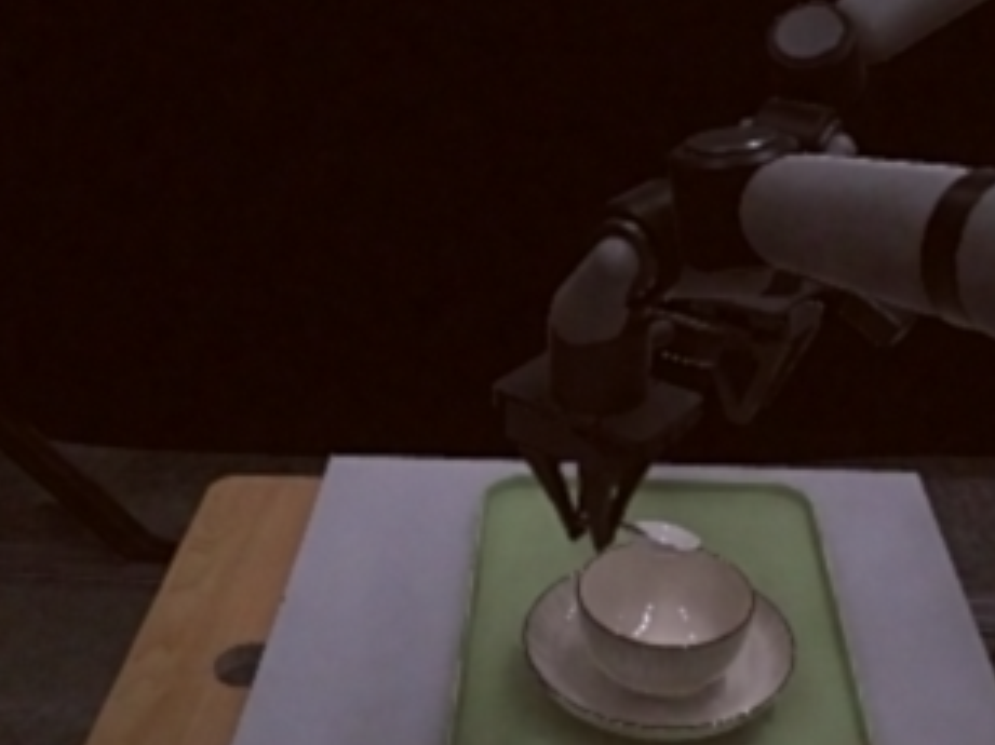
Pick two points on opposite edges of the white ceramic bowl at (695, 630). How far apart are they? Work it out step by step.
Real size ~ 10.7 cm
Opposite edges: (577, 620), (748, 628)
Size in pixels = sqrt((748 - 577)**2 + (628 - 620)**2) = 171 px
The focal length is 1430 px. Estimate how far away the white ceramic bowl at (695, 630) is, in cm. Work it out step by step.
Distance from the camera = focal length * real size / size in pixels = 1430 * 10.7 / 171 = 89.5 cm
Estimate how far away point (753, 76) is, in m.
1.987
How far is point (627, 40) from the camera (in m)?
1.940
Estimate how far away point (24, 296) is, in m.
2.133
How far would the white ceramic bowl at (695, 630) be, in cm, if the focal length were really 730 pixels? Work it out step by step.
Distance from the camera = focal length * real size / size in pixels = 730 * 10.7 / 171 = 45.7 cm
